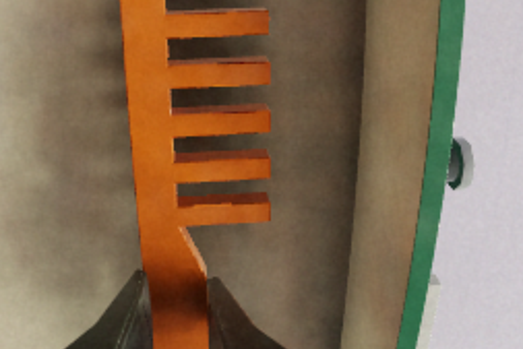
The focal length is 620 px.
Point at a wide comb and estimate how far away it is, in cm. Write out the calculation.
Pixel: (168, 224)
Edge pixels: (134, 185), (270, 175)
Apparent span = √((270 - 134)² + (185 - 175)²) = 136 px
True span ≈ 3.0 cm
Depth = focal length · true span / apparent span = 620 · 3.0 / 136 = 13.7 cm
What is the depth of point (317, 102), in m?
0.151
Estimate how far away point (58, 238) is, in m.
0.165
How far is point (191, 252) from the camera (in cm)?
14.2
